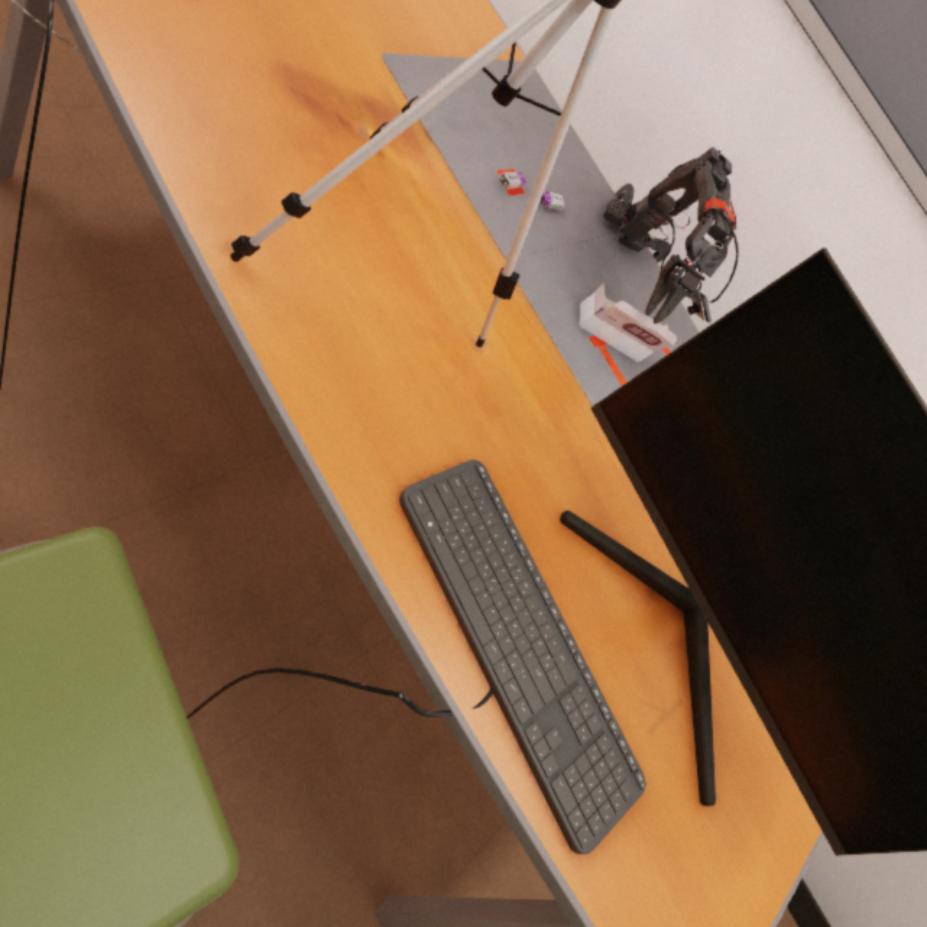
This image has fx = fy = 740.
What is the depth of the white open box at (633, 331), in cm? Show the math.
Actual span ≈ 15.1 cm
Edge pixels: (584, 300), (661, 349)
Span in the image = sqrt((661 - 584)^2 + (349 - 300)^2) = 91 px
Distance = focal length * actual span / span in the image = 740 * 15.1 / 91 = 122.8 cm
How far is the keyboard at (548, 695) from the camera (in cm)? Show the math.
Actual span ≈ 43.4 cm
Edge pixels: (437, 472), (614, 827)
Span in the image = sqrt((614 - 437)^2 + (827 - 472)^2) = 397 px
Distance = focal length * actual span / span in the image = 740 * 43.4 / 397 = 80.9 cm
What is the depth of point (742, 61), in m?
1.40
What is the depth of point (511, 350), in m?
1.07
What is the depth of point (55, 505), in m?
1.27
